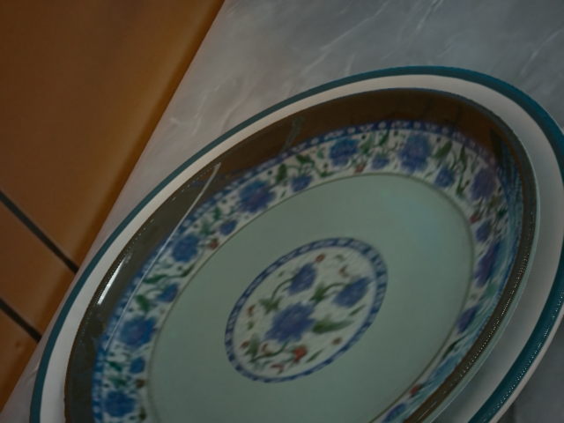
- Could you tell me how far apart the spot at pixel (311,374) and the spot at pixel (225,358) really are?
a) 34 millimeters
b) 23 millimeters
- a)
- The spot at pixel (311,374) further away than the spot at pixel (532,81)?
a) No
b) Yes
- a)
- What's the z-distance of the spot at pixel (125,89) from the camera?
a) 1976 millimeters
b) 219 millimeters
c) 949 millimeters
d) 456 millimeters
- d)
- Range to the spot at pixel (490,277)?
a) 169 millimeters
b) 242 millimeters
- b)
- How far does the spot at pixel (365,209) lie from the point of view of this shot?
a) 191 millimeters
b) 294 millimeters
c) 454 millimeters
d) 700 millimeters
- b)
